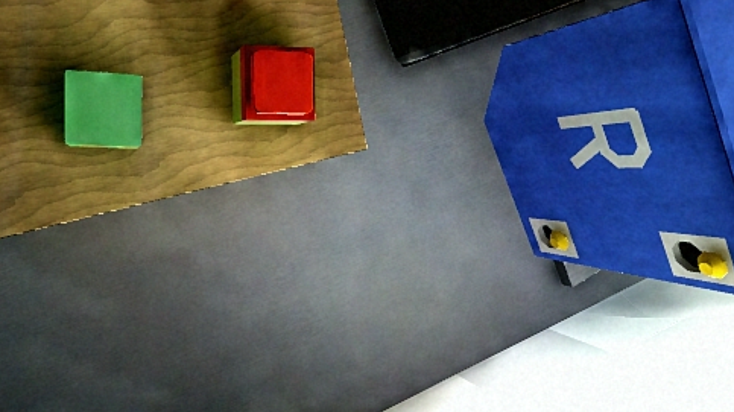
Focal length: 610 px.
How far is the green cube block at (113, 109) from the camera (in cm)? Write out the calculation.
Actual span ≈ 3.0 cm
Opposite edges: (63, 109), (141, 109)
Span in the image = 141 - 63 = 78 px
Depth = focal length * actual span / span in the image = 610 * 3.0 / 78 = 23.5 cm
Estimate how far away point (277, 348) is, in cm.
37.9
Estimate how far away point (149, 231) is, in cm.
35.0
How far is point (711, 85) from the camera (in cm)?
21.5
